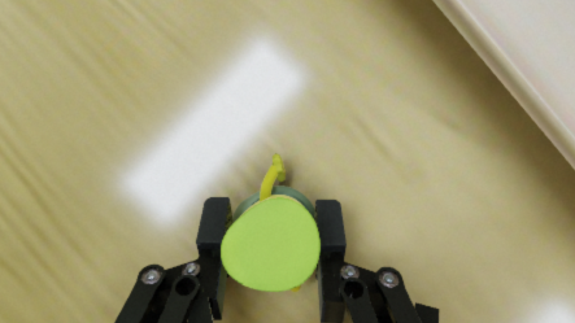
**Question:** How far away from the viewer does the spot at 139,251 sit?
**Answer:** 0.156 metres

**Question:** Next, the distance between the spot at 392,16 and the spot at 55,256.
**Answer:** 0.161 metres

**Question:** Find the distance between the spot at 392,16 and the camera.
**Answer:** 0.160 metres

